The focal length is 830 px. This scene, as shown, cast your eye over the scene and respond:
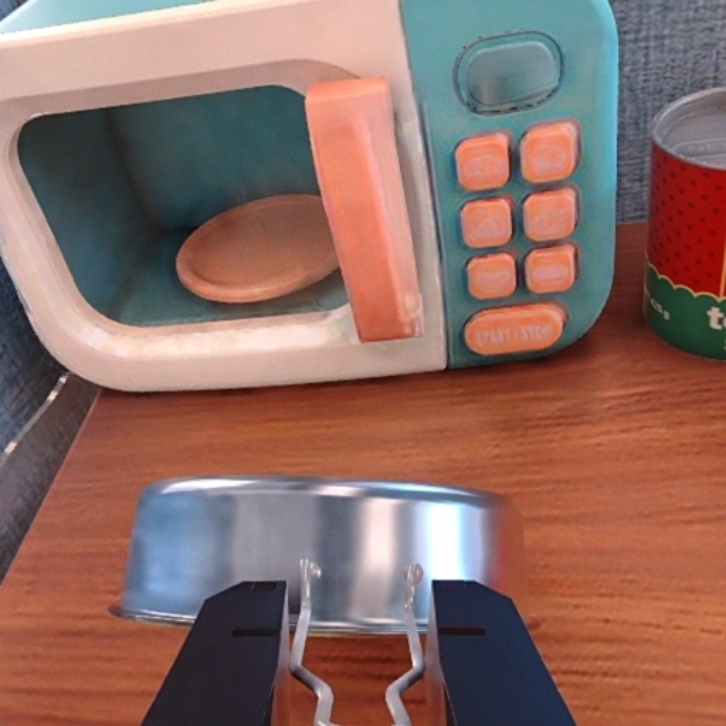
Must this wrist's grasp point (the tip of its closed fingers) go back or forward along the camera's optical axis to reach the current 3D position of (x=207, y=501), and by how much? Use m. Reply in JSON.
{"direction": "forward", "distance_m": 0.034}

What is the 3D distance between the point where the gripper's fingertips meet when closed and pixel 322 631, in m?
0.021

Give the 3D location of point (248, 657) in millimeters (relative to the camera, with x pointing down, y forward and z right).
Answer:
(39, 110, -15)

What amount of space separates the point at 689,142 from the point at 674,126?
0.014m

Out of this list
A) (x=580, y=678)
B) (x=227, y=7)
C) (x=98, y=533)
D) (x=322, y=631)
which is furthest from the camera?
(x=98, y=533)

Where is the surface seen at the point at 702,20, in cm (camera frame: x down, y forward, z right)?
(-14.3, 34.5, 14.1)

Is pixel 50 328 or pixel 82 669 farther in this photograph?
pixel 50 328

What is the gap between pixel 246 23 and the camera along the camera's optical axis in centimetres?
25.1

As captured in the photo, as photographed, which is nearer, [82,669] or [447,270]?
[82,669]

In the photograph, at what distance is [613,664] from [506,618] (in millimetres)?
133

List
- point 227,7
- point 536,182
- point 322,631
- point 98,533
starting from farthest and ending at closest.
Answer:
1. point 98,533
2. point 536,182
3. point 227,7
4. point 322,631

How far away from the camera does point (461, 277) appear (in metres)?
0.305

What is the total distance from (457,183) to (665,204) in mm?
76

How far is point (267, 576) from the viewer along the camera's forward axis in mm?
153

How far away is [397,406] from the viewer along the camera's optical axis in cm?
32.6

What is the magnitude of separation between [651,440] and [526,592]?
0.419 feet

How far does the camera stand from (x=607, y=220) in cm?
28.9

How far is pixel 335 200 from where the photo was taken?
0.269 meters

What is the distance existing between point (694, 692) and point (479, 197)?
0.165 meters

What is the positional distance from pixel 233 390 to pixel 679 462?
0.587 ft

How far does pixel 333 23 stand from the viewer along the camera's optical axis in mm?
250

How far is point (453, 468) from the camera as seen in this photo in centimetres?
29.6

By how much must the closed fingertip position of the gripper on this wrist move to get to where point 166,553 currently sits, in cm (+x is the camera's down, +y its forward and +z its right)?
(-0.2, 3.6, -3.8)

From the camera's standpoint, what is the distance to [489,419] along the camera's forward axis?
312 millimetres

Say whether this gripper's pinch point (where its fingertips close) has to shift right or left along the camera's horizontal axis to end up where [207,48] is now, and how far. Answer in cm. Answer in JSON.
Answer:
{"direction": "left", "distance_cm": 4.8}

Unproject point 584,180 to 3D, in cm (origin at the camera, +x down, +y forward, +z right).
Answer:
(-6.2, 27.9, 7.5)

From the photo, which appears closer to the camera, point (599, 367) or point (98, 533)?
point (98, 533)
